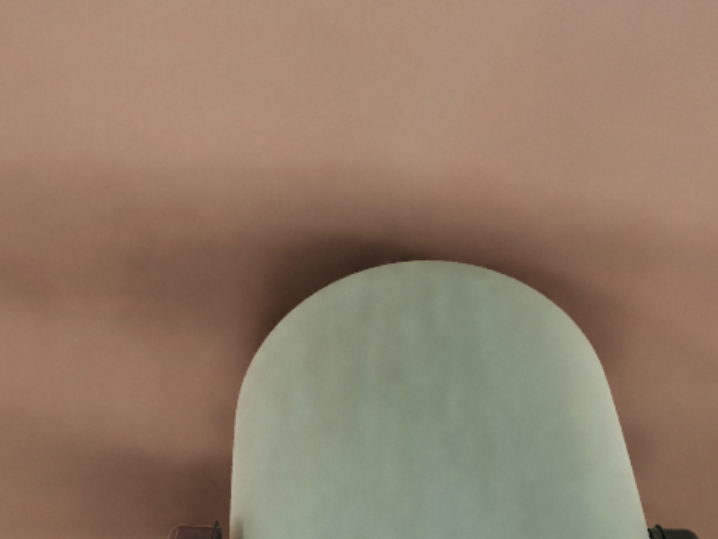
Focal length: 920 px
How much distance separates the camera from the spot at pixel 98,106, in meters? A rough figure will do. 0.18 m
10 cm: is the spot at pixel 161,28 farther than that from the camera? Yes
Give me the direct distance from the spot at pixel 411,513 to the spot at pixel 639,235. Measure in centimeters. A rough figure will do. 10 cm
